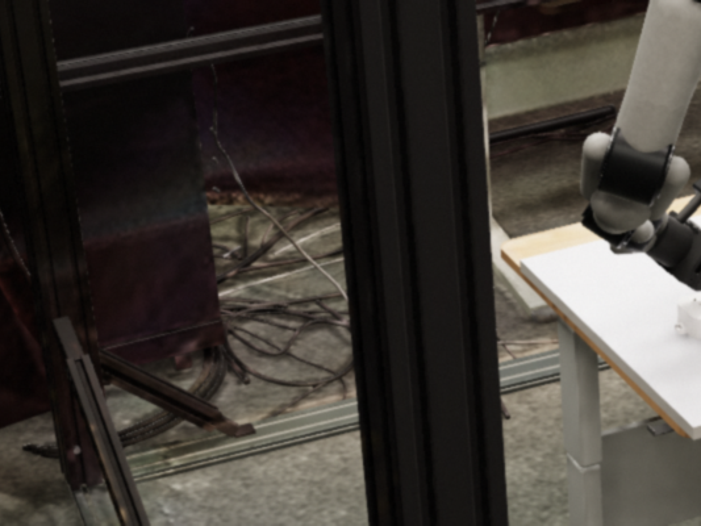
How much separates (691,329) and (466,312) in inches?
57.74

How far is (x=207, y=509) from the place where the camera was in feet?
13.16

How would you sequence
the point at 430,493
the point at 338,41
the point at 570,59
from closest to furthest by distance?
the point at 338,41, the point at 430,493, the point at 570,59

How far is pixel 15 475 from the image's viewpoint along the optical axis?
4160 mm

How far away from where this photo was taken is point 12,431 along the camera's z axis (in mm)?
4293

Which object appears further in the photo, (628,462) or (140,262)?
(140,262)

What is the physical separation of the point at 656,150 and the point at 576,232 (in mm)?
835

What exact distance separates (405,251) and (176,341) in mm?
2805

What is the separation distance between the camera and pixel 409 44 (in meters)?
1.54

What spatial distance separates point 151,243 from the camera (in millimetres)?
4298

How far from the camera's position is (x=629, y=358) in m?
3.04

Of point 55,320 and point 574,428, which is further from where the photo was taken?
point 55,320

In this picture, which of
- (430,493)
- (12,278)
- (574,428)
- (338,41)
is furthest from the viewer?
(12,278)

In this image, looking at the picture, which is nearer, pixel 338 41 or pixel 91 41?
pixel 338 41

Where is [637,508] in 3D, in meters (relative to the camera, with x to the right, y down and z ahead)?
(0.409, 0.350, 3.452)

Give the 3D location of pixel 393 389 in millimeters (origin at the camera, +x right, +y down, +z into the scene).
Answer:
(29, 86, 1639)

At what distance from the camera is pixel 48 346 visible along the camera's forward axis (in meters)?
3.96

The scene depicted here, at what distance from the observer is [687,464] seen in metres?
3.45

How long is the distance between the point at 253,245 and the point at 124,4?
90.1 centimetres

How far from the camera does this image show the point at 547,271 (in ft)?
10.73

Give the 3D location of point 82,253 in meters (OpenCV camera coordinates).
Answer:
(-0.430, -0.016, 3.888)

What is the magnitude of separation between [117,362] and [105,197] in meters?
0.35

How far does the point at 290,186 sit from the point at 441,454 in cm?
331.8
